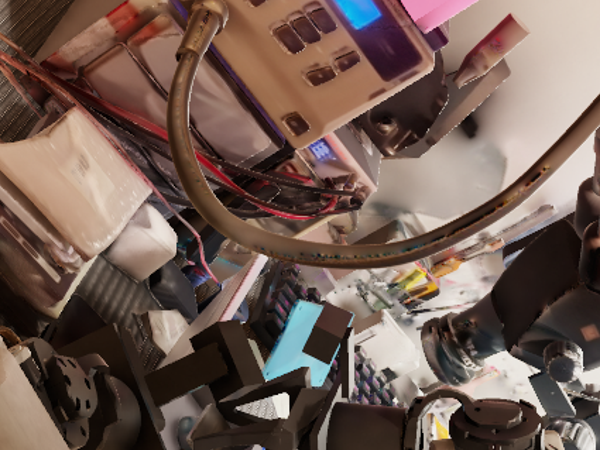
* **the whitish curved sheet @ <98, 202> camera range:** 93.6 centimeters
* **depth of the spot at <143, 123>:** 105.7 centimeters
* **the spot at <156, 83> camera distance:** 106.1 centimeters
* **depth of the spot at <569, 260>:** 114.3 centimeters
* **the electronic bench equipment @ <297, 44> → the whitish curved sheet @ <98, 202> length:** 21.9 centimeters
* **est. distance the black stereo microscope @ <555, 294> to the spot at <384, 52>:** 28.6 centimeters
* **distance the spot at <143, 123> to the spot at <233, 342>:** 38.0 centimeters
